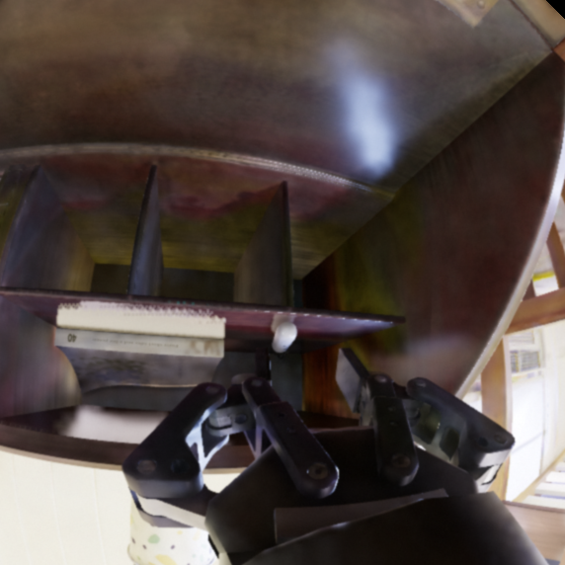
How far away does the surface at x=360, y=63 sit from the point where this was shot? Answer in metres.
Somewhere near 0.156 metres.

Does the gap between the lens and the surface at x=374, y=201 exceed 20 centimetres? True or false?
True

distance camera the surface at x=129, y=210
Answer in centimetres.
Roughly 29.5 centimetres from the viewpoint.

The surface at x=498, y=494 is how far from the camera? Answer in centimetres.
43.7 centimetres.

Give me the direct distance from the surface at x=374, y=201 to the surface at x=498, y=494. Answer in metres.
My estimate is 0.721 metres.

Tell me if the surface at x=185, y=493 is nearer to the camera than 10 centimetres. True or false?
True

